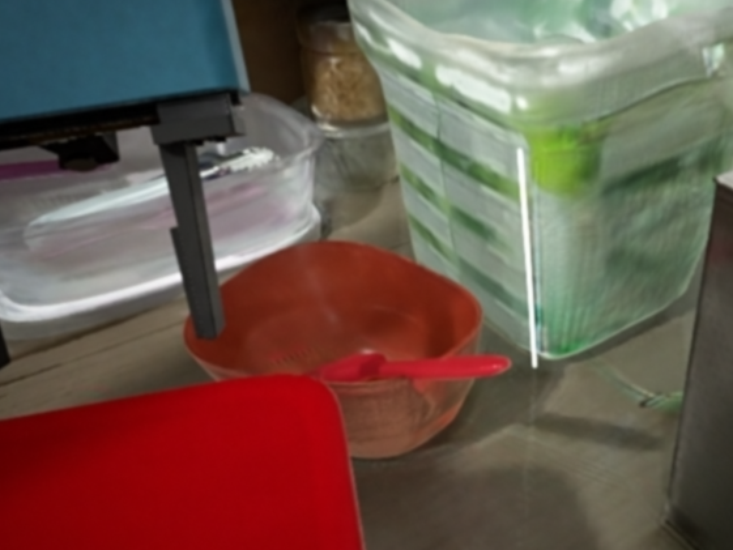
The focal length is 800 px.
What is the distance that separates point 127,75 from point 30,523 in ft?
0.463

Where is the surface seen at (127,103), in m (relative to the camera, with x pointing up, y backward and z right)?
(0.056, -0.285, -0.077)

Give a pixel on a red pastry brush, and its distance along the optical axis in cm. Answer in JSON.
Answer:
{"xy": [376, 363], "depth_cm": 38.1}

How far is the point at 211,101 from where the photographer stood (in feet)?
0.931

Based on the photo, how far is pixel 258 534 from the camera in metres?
0.211

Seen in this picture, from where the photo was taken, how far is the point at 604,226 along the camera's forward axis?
0.377 metres

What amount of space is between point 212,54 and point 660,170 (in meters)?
0.210

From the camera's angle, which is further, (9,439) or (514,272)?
(514,272)

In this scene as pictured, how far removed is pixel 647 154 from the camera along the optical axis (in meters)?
0.360

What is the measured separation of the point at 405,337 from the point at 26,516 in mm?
250

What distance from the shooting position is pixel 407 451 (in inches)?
15.12

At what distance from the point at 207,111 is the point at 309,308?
0.194 metres

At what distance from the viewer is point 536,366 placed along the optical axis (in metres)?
0.433

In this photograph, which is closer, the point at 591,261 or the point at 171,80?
the point at 171,80

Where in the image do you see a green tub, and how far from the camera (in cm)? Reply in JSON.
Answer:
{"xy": [553, 258], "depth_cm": 38.7}

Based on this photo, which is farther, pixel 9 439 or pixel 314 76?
pixel 314 76

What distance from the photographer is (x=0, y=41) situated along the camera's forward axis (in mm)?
275

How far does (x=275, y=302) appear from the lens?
0.451 metres

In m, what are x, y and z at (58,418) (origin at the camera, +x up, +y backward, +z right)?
(-0.044, -0.258, -0.093)
